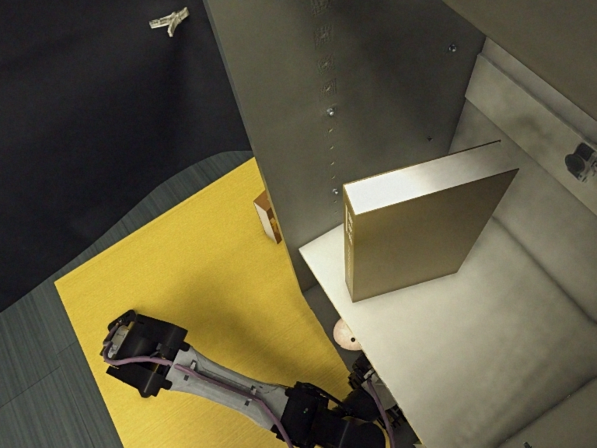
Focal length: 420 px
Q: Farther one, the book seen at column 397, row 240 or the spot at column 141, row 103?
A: Checking the book seen at column 397, row 240 against the spot at column 141, row 103, the farther from the camera turns out to be the spot at column 141, row 103.
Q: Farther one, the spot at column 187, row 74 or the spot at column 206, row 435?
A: Checking the spot at column 187, row 74 against the spot at column 206, row 435, the farther from the camera turns out to be the spot at column 187, row 74.
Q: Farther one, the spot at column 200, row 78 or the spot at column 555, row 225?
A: Checking the spot at column 200, row 78 against the spot at column 555, row 225, the farther from the camera turns out to be the spot at column 200, row 78.
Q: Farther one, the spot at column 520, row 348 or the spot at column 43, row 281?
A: Checking the spot at column 520, row 348 against the spot at column 43, row 281, the farther from the camera turns out to be the spot at column 43, row 281.
